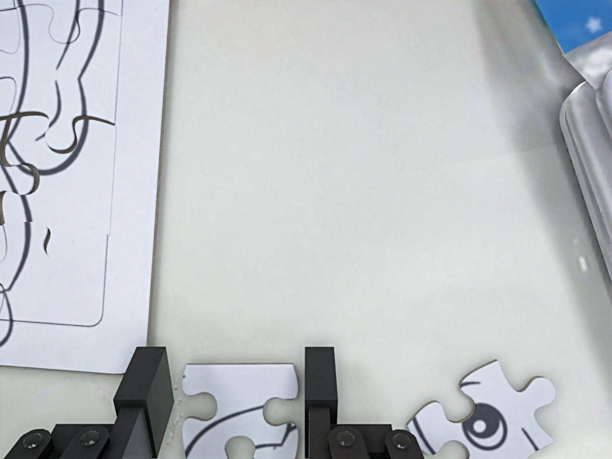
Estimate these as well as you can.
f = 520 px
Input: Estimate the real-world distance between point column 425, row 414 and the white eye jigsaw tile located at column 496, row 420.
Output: approximately 19 mm
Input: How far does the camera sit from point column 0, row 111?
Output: approximately 135 mm
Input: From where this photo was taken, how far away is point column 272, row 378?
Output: approximately 139 mm
